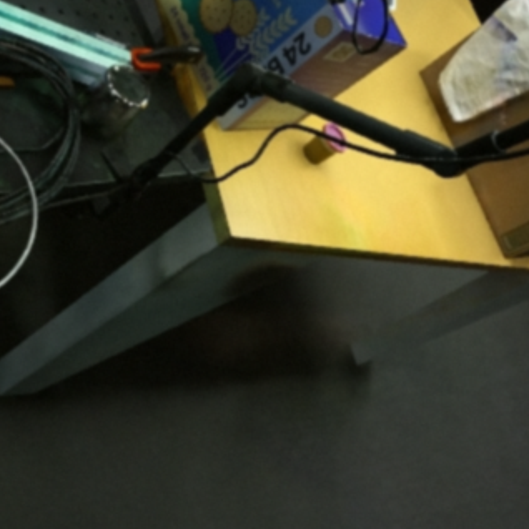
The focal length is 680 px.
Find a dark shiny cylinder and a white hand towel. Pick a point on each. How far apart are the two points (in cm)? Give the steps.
Dark shiny cylinder: at (107, 110), depth ≈ 76.2 cm
White hand towel: at (508, 47), depth ≈ 136.4 cm
Difference in the image plane ≈ 70.9 cm
Depth difference = 136.4 - 76.2 = 60.2 cm
Straight-line distance = √(difference in the image plane² + depth difference²) = √(70.9² + 60.2²) = 93.0 cm
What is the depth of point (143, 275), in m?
1.031
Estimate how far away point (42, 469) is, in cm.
135.0
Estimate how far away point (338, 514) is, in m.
1.821
